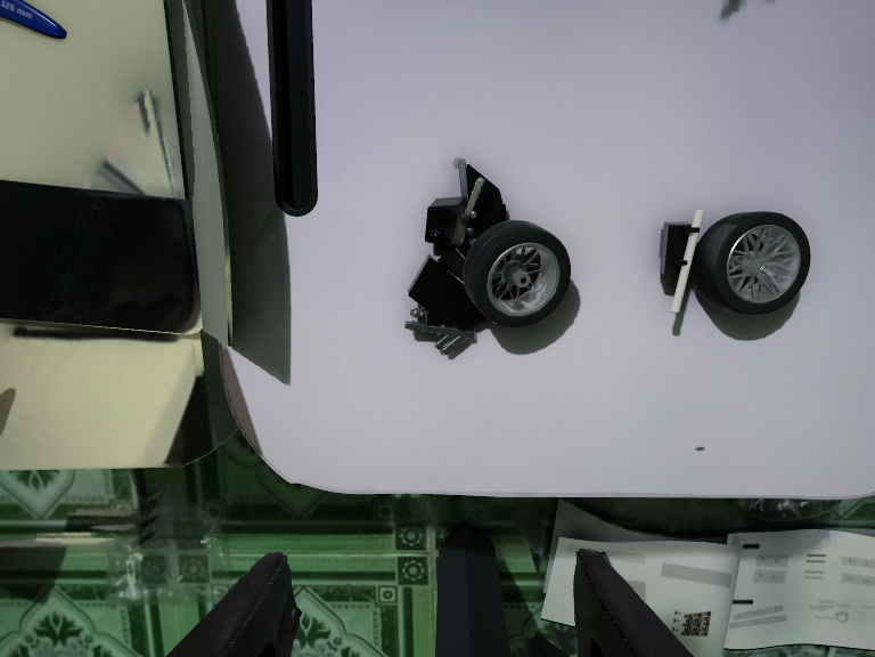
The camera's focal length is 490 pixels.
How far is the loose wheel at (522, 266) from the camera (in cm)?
22.2
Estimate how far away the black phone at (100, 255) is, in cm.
28.1
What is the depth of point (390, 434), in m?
0.272
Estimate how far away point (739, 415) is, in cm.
26.6
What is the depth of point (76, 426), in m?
0.303
